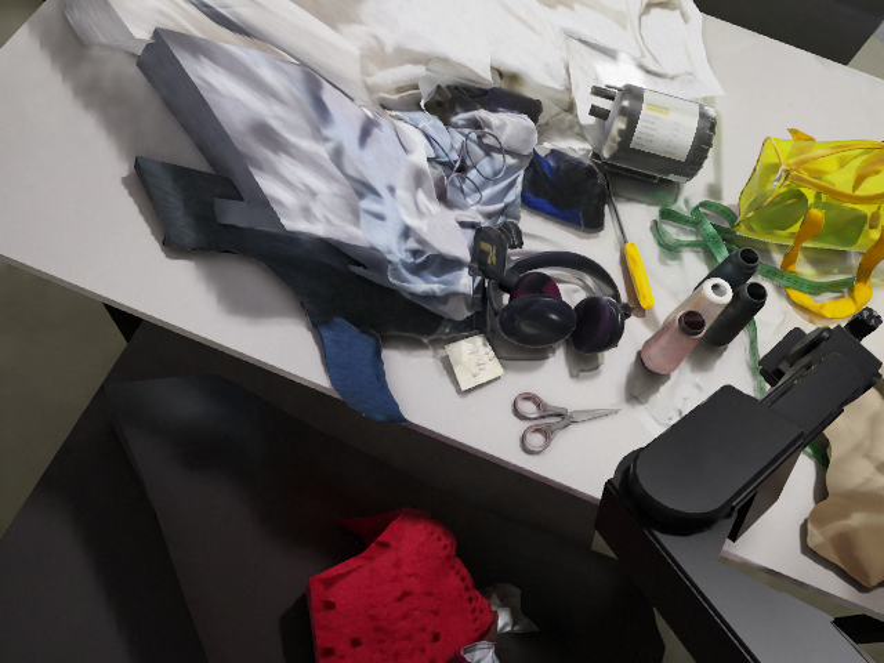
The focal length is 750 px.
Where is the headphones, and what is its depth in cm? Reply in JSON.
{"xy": [543, 312], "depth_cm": 94.6}
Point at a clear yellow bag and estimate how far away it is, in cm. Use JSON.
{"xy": [833, 216], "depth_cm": 105.2}
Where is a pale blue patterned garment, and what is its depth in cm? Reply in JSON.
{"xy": [352, 192], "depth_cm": 90.7}
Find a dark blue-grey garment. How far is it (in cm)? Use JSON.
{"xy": [314, 270], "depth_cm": 97.8}
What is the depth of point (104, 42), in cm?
107.7
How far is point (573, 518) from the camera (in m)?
1.278
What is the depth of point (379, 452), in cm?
128.7
